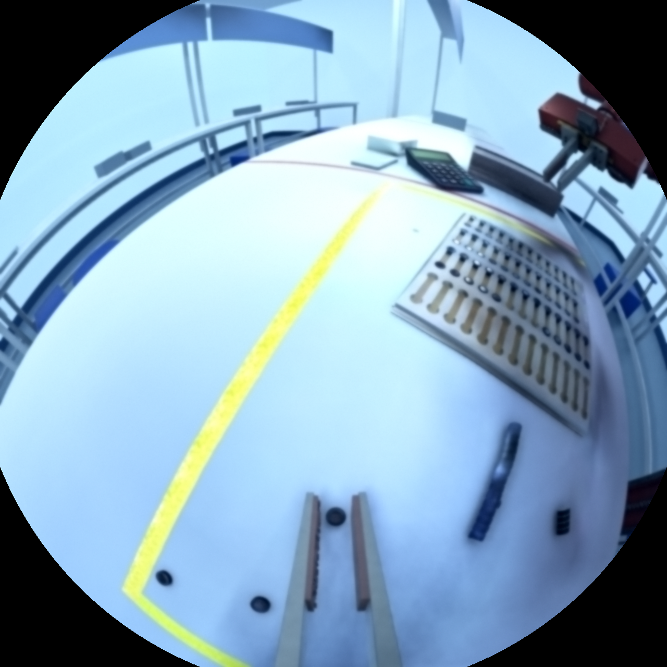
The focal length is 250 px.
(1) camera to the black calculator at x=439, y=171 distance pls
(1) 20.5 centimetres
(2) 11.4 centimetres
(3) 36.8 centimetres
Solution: 3
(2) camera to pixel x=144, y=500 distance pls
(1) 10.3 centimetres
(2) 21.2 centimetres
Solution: 1
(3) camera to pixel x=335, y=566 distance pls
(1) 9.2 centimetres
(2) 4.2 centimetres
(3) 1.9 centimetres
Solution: 1
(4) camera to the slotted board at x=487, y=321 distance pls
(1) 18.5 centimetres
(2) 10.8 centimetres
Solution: 1
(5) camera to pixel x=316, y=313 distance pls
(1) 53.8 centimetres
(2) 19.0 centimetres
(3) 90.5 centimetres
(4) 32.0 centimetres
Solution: 2
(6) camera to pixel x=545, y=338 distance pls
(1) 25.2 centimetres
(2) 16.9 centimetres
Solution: 2
